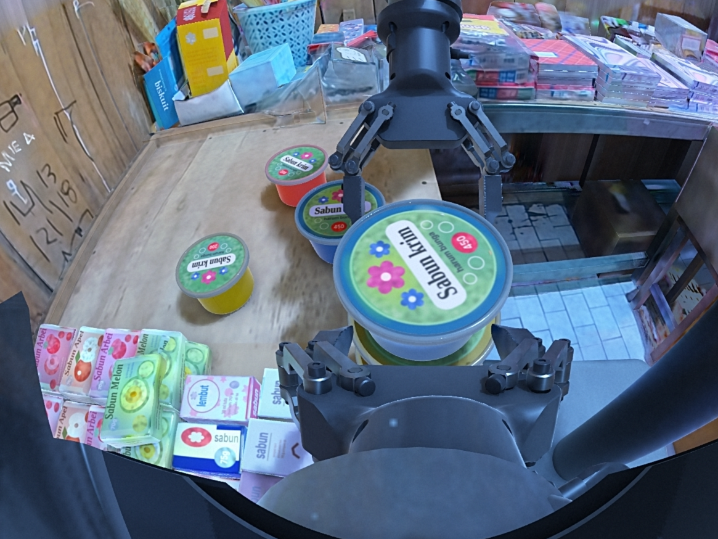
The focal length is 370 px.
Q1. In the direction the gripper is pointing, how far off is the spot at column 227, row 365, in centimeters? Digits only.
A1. 12.5

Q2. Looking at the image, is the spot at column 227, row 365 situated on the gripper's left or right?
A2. left

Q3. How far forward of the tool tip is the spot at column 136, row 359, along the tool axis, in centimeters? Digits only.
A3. 5.0

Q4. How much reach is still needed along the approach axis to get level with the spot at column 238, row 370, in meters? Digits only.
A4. 0.122

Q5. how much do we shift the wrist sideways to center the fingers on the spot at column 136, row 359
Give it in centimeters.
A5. left: 28.2

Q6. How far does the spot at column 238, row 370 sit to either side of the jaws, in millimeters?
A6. left: 196

